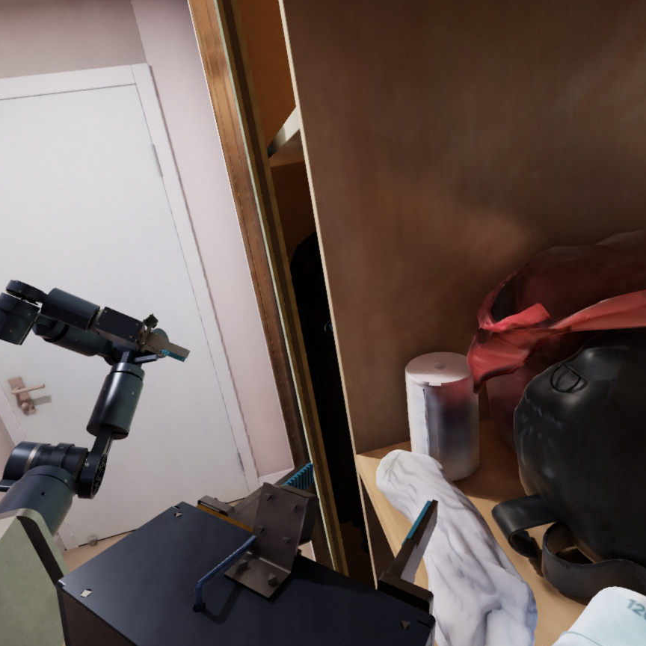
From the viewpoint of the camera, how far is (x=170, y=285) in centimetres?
190.2

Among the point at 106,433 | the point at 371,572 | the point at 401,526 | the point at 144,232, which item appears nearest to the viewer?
the point at 401,526

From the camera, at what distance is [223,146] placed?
23.70 inches

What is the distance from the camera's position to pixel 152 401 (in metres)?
2.04

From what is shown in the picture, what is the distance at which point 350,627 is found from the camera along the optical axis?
0.564 ft

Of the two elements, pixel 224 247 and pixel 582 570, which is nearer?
pixel 582 570

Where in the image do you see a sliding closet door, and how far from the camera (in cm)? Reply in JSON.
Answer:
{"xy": [242, 188], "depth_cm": 62.4}

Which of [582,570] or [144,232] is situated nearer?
[582,570]

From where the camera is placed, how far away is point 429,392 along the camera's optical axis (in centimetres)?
44.6

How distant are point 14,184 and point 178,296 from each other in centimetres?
73.4

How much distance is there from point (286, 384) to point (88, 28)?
5.532ft

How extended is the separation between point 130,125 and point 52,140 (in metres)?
0.29

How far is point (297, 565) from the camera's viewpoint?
0.20 m

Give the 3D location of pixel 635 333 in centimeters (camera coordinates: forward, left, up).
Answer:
(33.4, -25.4, -0.8)

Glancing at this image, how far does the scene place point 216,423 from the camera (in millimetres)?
2151

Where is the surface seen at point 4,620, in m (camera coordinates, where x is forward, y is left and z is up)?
(0.500, 0.377, -0.352)

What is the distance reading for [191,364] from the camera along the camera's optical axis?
79.97 inches

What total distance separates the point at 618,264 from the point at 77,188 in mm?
1896
